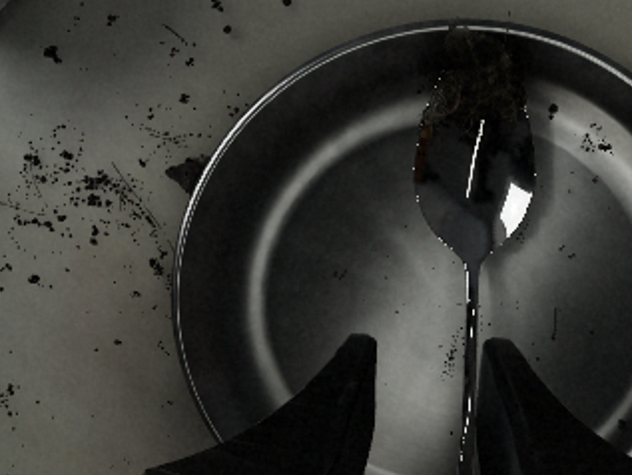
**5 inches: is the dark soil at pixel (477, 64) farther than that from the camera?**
yes

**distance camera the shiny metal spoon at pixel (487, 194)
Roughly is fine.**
0.17 metres

